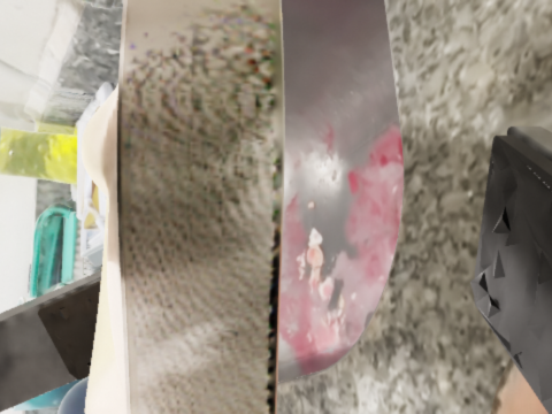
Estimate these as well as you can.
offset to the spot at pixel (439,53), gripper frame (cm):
right 9.1, down 1.4, forward 24.3
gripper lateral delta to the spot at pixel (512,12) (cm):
right 10.7
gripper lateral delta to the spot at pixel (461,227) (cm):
right 9.3
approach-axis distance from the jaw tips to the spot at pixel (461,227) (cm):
19.5
